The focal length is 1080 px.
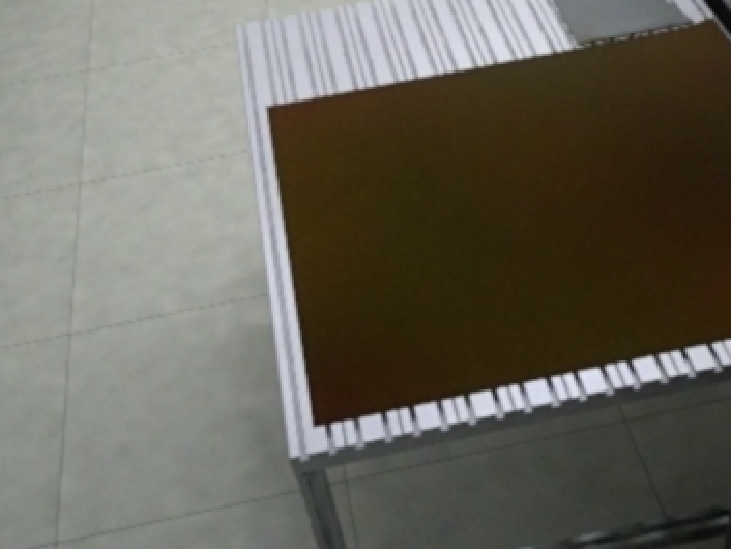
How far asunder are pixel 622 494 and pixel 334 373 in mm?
826

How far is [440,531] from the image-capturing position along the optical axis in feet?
6.994

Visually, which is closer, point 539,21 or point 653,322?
point 653,322

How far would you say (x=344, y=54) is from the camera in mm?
2220

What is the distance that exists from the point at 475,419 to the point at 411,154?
61.0 cm

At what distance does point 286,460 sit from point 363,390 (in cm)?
79.4

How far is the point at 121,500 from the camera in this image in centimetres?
229.6

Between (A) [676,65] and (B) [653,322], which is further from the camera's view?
(A) [676,65]

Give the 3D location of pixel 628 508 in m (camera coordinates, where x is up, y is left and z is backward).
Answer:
(-0.461, -0.518, -2.107)

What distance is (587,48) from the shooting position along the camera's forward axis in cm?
212.4

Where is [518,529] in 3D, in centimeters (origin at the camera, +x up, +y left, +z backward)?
(-50.0, -30.1, -210.9)

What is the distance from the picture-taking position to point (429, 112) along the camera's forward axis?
203.7 cm

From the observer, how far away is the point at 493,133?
1.965 m

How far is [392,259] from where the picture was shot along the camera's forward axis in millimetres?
1758

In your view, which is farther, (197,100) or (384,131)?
(197,100)

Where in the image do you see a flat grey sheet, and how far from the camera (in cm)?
[611,17], 218.2 cm

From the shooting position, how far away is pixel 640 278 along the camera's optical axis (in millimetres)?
1653

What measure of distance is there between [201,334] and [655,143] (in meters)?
1.219
